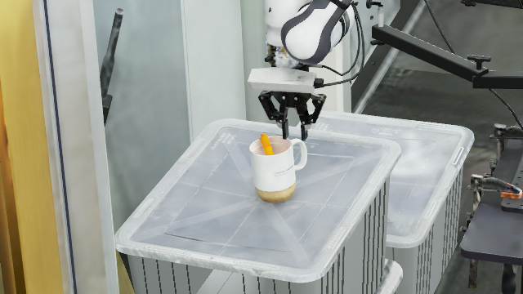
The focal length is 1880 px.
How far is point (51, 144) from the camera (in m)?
3.479
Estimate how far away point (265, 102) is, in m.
3.806
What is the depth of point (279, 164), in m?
3.839
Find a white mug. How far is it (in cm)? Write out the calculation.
Location: (269, 177)
Endpoints: (278, 136), (278, 202)
Size in pixels = 202 - 136 = 66 px
Actual size ≈ 13.7 cm
Distance from the camera = focal length * actual size / size in pixels = 1880 * 13.7 / 66 = 390.2 cm
